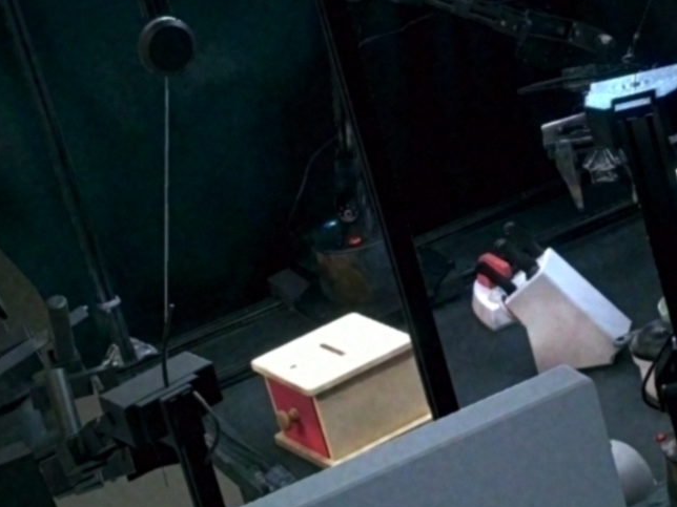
- Tell me how far into the scene the surface at (x=233, y=337) sits, measured from the camera. Measure in feet.
- The distance between the lens and the surface at (x=233, y=337) is 11.1 ft.
- Say whether the white block at (x=560, y=305) is located less than 17 ft from the camera that shot this. Return a boolean.
- true
- Please tell me the depth of the surface at (x=340, y=283) as seen from the camera. Measure in feet.
- The z-distance from the camera to the surface at (x=340, y=283) is 10.7 ft.
